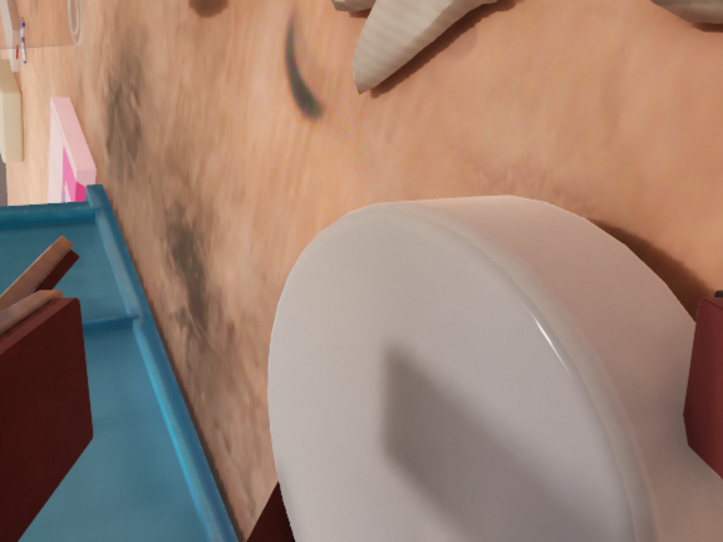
### what is distance of the pink rectangular pack located at (x=70, y=139) to the camera
Round it. Tell me briefly.
Approximately 60 centimeters.

### Find the distance between the spot at (x=645, y=319) and the camera. Round it. Tell me briefly.
Looks like 11 centimeters.

### Compute the depth of the cream rectangular block located at (x=5, y=88) in camera coordinates. Round it. Answer in a sentence.
The depth is 91 centimeters.

### How far is the spot at (x=364, y=385) from me, looking through this camera? Round it. Tell me briefly.
Estimated at 15 centimeters.

